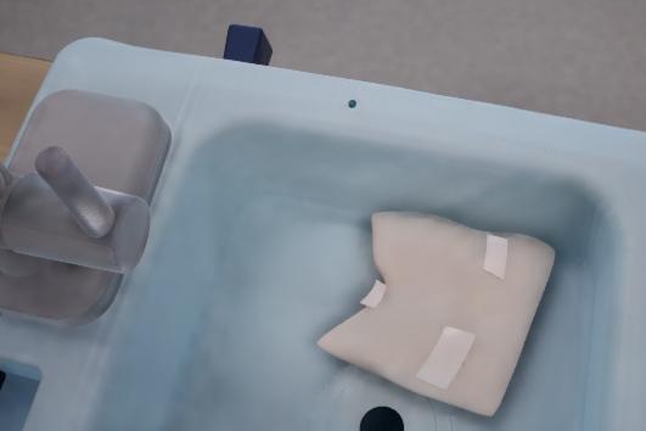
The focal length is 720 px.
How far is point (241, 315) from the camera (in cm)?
31.2
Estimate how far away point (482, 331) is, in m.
0.291
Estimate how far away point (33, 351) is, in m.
0.251
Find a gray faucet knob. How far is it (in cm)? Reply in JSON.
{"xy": [43, 207], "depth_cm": 21.5}
